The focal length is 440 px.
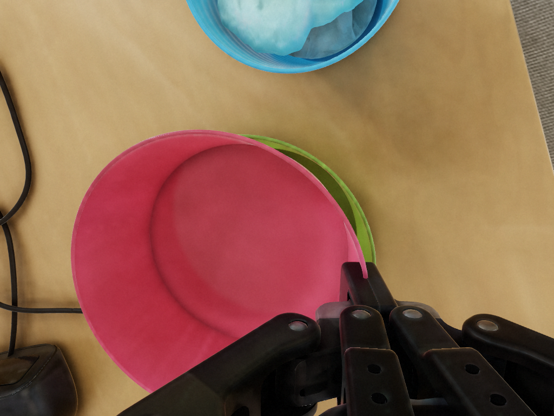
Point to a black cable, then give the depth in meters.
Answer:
(4, 221), 0.280 meters

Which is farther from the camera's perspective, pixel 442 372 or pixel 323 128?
pixel 323 128

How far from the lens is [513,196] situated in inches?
8.40

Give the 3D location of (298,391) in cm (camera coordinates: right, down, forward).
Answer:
(0.6, 4.8, 11.4)

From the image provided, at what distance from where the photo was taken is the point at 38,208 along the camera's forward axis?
0.279 m

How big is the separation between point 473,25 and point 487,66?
2.0 cm

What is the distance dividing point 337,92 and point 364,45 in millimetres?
25

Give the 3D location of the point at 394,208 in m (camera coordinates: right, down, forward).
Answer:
(0.061, 0.000, 0.228)

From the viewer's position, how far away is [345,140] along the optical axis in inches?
8.87

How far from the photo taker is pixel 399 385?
0.087m

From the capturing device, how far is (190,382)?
0.093m

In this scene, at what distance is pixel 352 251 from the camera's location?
181 mm

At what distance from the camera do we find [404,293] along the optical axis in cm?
23.7

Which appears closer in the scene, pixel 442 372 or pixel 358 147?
pixel 442 372

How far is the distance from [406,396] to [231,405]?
0.036 m

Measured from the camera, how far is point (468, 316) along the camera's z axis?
23.3 centimetres

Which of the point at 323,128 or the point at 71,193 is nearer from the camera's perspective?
the point at 323,128

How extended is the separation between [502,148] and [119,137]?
205 mm
